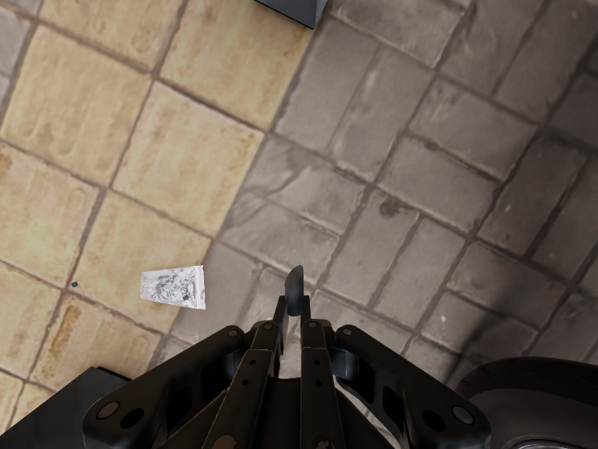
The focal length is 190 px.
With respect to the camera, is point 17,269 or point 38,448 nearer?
point 38,448

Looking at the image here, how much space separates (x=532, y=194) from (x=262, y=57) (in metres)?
0.503

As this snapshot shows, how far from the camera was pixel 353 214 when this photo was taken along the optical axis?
323mm

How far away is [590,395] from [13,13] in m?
0.921

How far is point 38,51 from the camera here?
30.0cm

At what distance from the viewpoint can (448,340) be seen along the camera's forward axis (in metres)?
0.343

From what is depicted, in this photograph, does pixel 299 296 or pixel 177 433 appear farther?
pixel 299 296

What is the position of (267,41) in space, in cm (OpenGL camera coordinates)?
(-5.0, 28.9, -29.8)

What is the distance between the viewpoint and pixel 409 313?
0.339 metres

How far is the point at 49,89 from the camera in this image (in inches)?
12.02

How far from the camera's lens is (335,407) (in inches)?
2.29

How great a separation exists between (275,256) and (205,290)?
0.457 ft

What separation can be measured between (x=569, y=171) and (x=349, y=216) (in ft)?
1.230

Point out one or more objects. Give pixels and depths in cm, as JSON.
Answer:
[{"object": "dark grey cylinder", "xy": [296, 280], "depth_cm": 13.8}]

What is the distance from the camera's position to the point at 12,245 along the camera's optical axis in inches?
12.96

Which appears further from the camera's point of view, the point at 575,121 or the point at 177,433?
the point at 575,121

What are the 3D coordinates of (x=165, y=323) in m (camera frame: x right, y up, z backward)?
(-0.243, -0.180, -0.342)

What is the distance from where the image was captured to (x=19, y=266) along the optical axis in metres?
0.333
